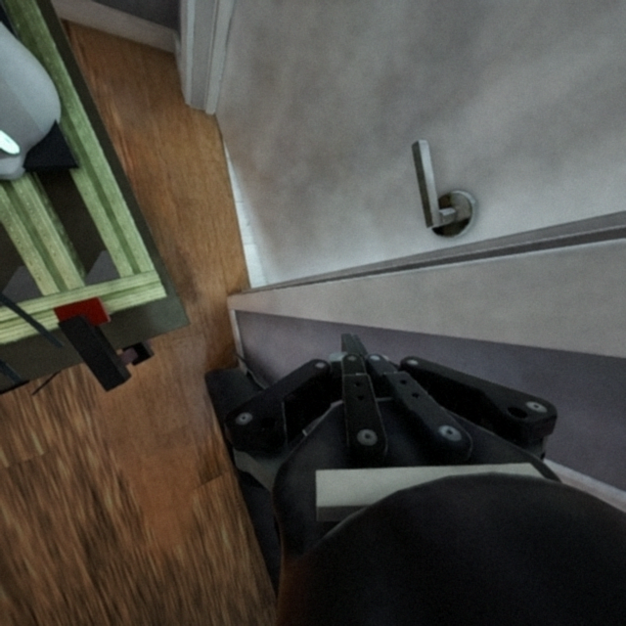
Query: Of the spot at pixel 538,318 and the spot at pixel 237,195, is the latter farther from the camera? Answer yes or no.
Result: yes
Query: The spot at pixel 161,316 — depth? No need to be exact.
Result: 35 cm.
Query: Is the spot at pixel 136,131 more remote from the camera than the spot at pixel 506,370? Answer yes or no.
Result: yes
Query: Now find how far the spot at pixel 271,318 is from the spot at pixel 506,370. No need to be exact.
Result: I'd say 52 cm.
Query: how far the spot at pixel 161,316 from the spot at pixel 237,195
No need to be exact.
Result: Estimated: 95 cm.
